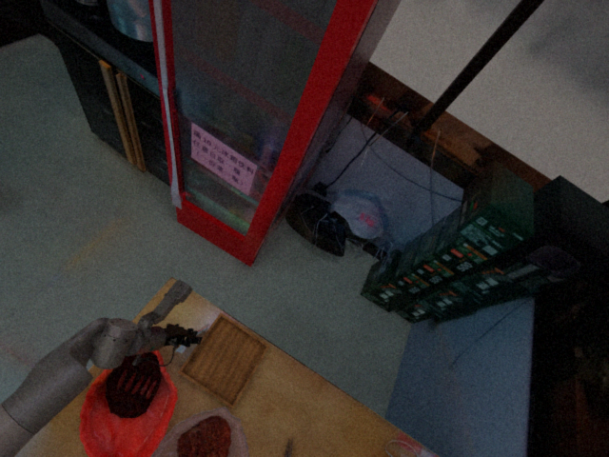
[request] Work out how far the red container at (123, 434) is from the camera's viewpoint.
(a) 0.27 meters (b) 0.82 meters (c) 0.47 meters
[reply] b
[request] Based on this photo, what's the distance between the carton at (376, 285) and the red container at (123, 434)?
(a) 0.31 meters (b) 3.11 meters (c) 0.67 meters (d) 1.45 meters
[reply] d
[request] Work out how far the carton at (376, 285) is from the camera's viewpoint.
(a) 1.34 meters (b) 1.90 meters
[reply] b
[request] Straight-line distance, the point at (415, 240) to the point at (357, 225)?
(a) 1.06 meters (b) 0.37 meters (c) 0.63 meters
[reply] b
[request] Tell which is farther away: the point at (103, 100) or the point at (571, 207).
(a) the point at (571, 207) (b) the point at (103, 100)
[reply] b
